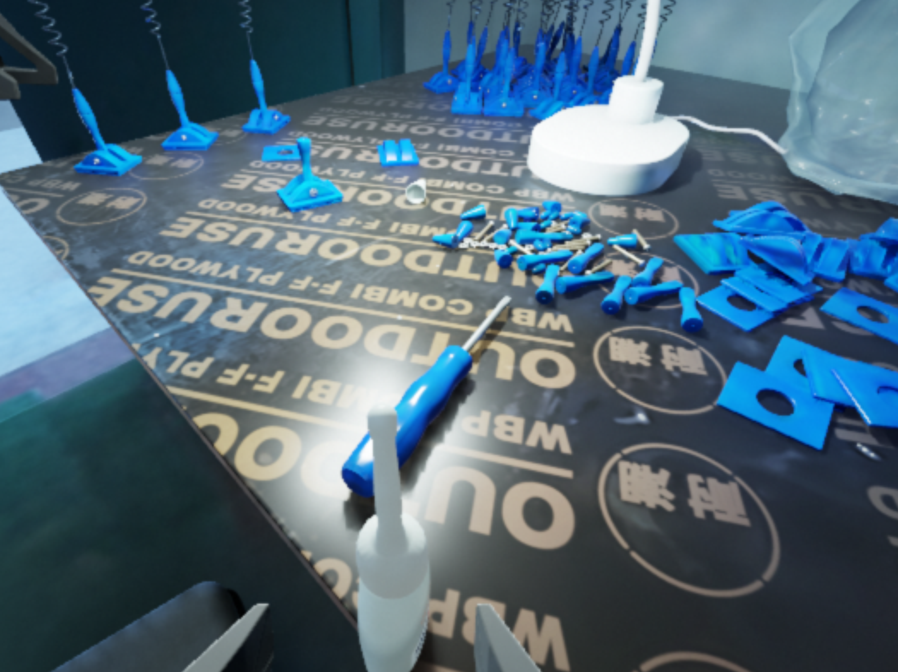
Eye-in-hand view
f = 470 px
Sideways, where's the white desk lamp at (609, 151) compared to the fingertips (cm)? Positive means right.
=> 16.9
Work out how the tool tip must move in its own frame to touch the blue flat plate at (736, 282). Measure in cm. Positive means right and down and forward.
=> [20.5, -5.1, 19.8]
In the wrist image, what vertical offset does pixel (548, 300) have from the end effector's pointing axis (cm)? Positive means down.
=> -4.3
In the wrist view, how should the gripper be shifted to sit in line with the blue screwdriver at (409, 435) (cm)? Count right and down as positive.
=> [0.8, -0.6]
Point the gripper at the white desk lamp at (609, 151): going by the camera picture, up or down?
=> up
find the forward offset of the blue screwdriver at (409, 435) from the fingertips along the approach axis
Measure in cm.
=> 8.5
